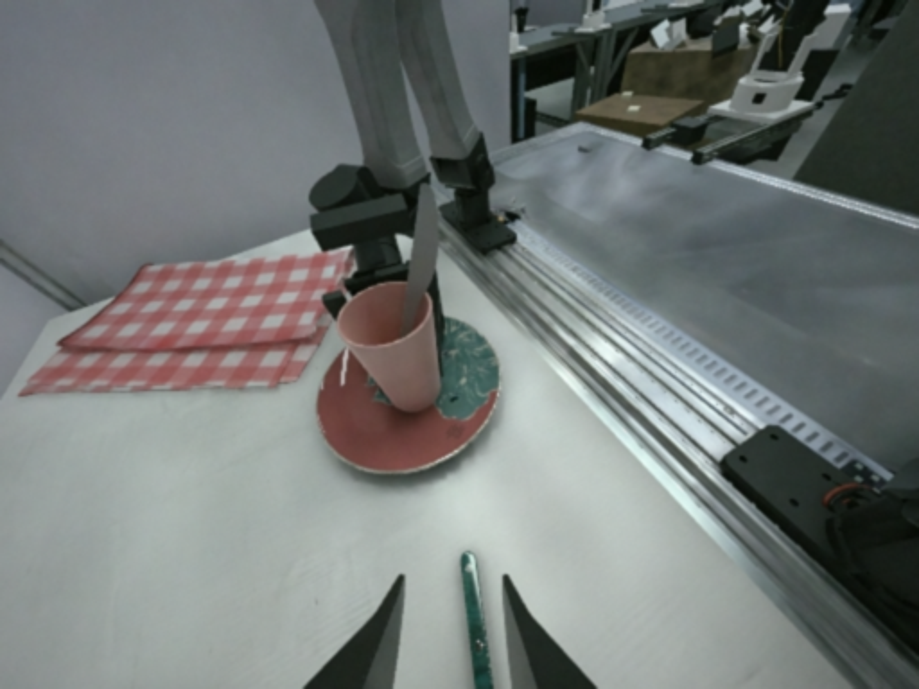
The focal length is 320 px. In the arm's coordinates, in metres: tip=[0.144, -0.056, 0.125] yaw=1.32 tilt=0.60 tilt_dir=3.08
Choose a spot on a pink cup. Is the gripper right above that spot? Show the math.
Pink cup: at (402, 366)
Spot straight below the gripper: (476, 600)
Gap right in the picture: about -0.052 m
Gap up in the picture: about 0.160 m
Picture right, in the arm's axes = (cos(yaw), sin(yaw)) = (cos(1.32), sin(1.32)) = (0.248, 0.969)
Picture up, in the arm's axes = (-sin(yaw), cos(yaw)) = (-0.969, 0.248)
Move = gap right * picture right + gap up * picture up = -0.052 * (0.248, 0.969) + 0.160 * (-0.969, 0.248) = (-0.168, -0.011) m
New position = tip + move = (0.144, -0.056) + (-0.168, -0.011) = (-0.024, -0.067) m
Distance to move = sqrt((-0.168)^2 + (-0.011)^2) = 0.168 m
Lined up (within 0.02 m)? 0.168 >= 0.02, so no
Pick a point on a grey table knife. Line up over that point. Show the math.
Grey table knife: at (426, 252)
Spot straight below the gripper: (476, 600)
Gap right in the picture: about -0.020 m
Gap up in the picture: about 0.223 m
Picture right, in the arm's axes = (cos(yaw), sin(yaw)) = (cos(1.32), sin(1.32)) = (0.248, 0.969)
Picture up, in the arm's axes = (-sin(yaw), cos(yaw)) = (-0.969, 0.248)
Move = gap right * picture right + gap up * picture up = -0.020 * (0.248, 0.969) + 0.223 * (-0.969, 0.248) = (-0.221, 0.036) m
New position = tip + move = (0.144, -0.056) + (-0.221, 0.036) = (-0.077, -0.020) m
Distance to move = sqrt((-0.221)^2 + 0.036^2) = 0.224 m
Lined up to begin with (within 0.02 m)? 0.224 >= 0.02, so no
